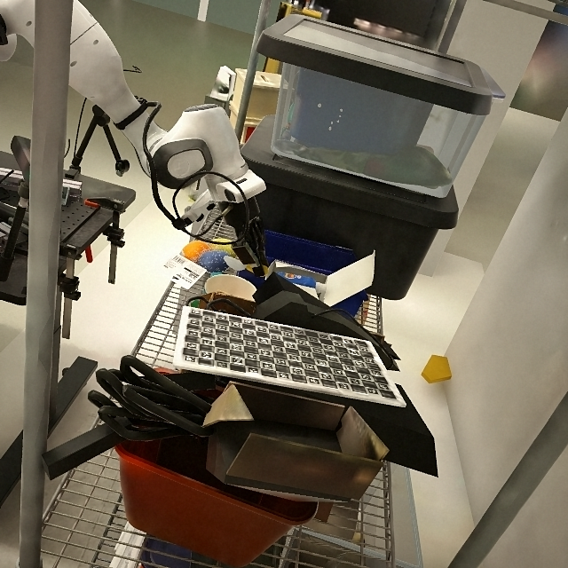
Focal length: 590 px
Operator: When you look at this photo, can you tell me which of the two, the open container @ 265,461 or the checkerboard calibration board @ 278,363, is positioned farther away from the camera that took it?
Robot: The checkerboard calibration board
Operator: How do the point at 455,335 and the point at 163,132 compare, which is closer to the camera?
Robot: The point at 163,132
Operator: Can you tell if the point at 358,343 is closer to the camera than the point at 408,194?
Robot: Yes
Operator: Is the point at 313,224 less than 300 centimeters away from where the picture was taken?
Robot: Yes
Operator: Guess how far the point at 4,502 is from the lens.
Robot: Approx. 164.2 centimeters
